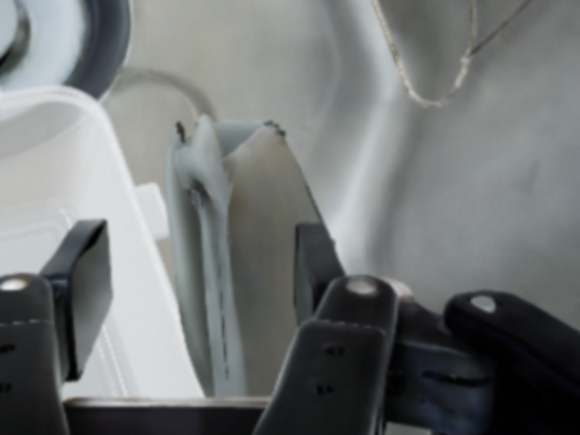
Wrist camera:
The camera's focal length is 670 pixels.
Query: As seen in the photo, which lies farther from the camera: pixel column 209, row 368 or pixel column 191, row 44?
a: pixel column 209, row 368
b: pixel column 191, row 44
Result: b
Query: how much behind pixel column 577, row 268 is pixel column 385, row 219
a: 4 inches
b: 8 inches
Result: a
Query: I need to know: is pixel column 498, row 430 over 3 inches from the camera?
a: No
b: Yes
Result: b
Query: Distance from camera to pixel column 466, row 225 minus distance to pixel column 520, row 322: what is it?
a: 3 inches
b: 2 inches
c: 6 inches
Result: c
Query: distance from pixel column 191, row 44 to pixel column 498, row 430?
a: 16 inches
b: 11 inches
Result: b
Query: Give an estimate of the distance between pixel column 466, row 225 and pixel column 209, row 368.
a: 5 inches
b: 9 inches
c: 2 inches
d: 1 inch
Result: a
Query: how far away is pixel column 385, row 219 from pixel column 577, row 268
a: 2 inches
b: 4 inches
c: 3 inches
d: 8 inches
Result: b
